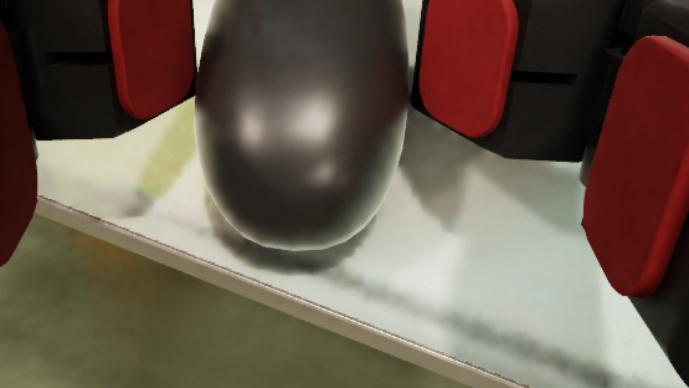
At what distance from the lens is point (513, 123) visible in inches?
4.87

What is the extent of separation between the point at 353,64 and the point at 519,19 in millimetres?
39

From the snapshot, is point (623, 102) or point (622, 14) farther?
point (622, 14)

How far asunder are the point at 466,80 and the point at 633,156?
0.182 ft

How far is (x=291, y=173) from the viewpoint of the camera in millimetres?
125

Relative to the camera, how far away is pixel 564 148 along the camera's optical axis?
126mm

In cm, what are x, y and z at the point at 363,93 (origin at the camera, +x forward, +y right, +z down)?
(13.0, 0.4, -2.4)

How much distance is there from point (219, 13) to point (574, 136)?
0.095m

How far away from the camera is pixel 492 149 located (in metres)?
0.130

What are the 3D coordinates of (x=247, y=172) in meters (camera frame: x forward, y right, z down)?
(0.126, -0.022, -0.005)

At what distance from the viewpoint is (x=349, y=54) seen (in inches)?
5.23

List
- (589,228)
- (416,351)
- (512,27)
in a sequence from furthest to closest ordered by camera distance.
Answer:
(416,351)
(512,27)
(589,228)

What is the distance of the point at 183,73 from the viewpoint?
14.2 cm

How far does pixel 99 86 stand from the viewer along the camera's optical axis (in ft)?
0.391

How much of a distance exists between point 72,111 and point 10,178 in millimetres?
44

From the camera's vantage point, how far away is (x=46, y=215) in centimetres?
17.2

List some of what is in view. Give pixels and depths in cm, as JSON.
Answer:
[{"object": "computer mouse", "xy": [276, 93], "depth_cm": 12.7}]

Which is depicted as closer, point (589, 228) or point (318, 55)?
point (589, 228)
